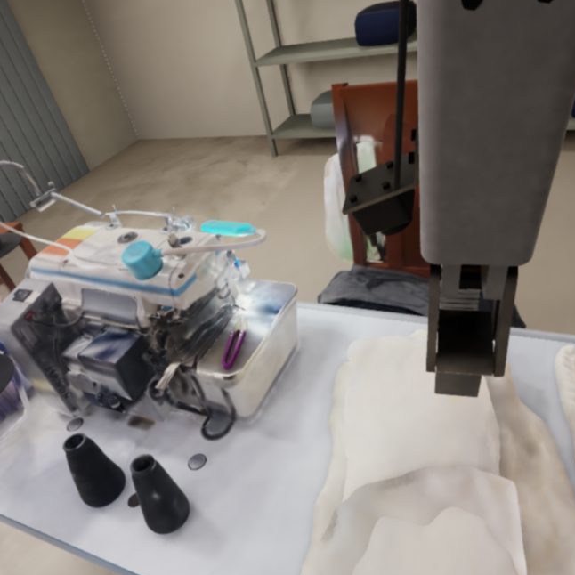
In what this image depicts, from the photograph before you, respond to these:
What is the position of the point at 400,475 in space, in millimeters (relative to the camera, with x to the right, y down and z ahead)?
(125, 207, 525)

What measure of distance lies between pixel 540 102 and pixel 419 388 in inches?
20.72

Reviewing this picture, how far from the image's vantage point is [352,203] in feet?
0.712

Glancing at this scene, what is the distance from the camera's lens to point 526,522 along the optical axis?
1.592 feet

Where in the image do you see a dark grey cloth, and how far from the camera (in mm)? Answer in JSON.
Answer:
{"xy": [376, 285], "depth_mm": 1332}

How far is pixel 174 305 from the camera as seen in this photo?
0.660 m

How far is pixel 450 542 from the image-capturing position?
18.01 inches

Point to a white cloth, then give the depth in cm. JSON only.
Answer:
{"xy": [435, 456], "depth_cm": 53.6}

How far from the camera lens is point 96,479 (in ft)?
2.130

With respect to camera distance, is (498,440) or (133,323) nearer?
(498,440)

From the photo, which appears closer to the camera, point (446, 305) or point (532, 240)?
point (532, 240)

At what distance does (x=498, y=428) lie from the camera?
0.553 metres

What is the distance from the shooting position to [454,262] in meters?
0.179

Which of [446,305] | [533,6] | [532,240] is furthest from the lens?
[446,305]

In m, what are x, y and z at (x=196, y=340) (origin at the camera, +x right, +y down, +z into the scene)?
(-0.134, 0.080, 0.734)

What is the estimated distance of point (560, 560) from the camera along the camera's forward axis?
465mm

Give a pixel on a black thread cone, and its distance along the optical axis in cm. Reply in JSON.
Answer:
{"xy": [83, 458], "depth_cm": 63.3}

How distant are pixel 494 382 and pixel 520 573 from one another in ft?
0.791

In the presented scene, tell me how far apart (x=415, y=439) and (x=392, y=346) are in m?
0.165

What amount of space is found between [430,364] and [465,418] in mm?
399
